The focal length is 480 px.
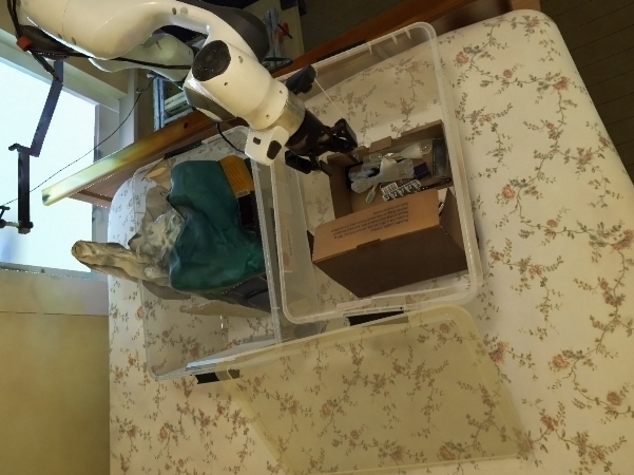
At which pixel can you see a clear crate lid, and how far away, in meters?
(417, 381), 0.910 meters

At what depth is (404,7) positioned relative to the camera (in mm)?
1146

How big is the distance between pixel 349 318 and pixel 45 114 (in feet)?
3.410

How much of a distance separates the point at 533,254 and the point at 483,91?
392 mm

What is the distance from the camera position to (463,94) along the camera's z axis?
112.0cm

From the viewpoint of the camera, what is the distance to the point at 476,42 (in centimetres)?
112.8

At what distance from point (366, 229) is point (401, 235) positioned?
8.3 centimetres

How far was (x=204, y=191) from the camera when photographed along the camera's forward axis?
113.0cm

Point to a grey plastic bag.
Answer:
(170,225)

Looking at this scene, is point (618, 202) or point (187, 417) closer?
point (618, 202)

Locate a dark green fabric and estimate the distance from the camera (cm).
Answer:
(213,264), 113.3 cm

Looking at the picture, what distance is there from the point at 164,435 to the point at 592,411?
43.61 inches

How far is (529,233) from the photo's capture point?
100.3cm

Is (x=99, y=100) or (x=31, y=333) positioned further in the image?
(x=99, y=100)

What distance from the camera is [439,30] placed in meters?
1.246

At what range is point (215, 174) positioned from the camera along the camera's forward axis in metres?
1.169

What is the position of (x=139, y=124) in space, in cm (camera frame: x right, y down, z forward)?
(-83.0, -53.2, 221.6)

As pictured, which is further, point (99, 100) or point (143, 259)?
point (99, 100)

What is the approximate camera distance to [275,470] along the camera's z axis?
4.000ft

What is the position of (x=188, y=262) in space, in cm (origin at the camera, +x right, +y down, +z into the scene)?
(-31.2, 5.9, 115.6)
